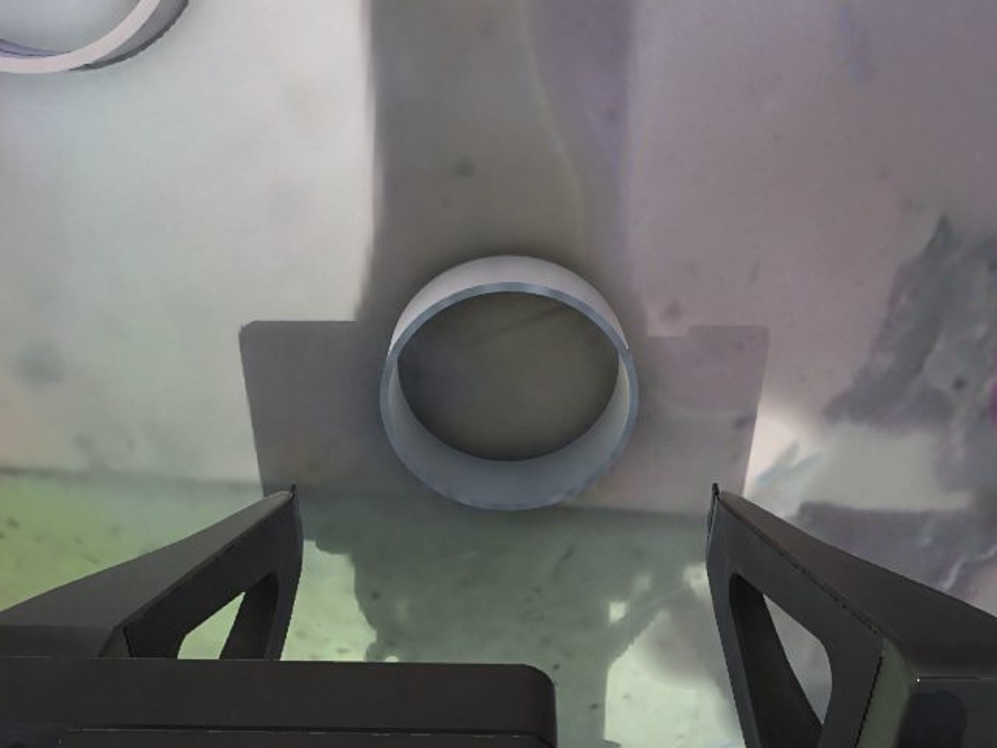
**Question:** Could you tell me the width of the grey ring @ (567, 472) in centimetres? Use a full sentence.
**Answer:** The physical width of the grey ring @ (567, 472) comes out to 6.0 cm.

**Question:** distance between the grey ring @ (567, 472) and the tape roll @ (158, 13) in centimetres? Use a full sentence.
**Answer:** The vector from the grey ring @ (567, 472) to the tape roll @ (158, 13) has a length of 13.7 cm.

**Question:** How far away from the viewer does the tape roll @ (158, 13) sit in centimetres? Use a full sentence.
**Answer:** The camera is separated from the tape roll @ (158, 13) by 16.4 cm.

